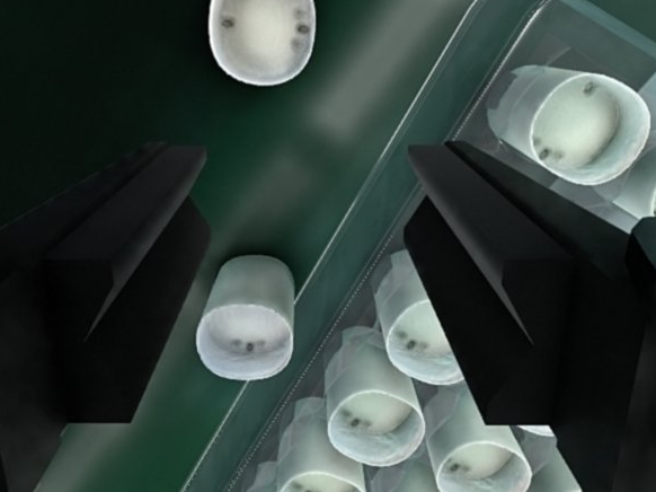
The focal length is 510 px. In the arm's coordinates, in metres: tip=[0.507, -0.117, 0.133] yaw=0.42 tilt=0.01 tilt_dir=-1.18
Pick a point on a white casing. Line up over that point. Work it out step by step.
White casing: pixel (282, 17)
Where the gripper would land: (307, 129)
Gap right in the picture: about -0.007 m
Gap up in the picture: about 0.036 m
Picture right, in the arm's axes = (cos(yaw), sin(yaw)) = (cos(0.42), sin(0.42)) = (0.913, 0.408)
Picture up, in the arm's axes = (-sin(yaw), cos(yaw)) = (-0.408, 0.913)
Move = gap right * picture right + gap up * picture up = -0.007 * (0.913, 0.408) + 0.036 * (-0.408, 0.913) = (-0.021, 0.030) m
Goal = tip + move = (0.507, -0.117) + (-0.021, 0.030) = (0.486, -0.087) m
Length of the move = sqrt((-0.021)^2 + 0.030^2) = 0.037 m
Lined up before the move (within 0.02 m)? 0.037 >= 0.02, so no
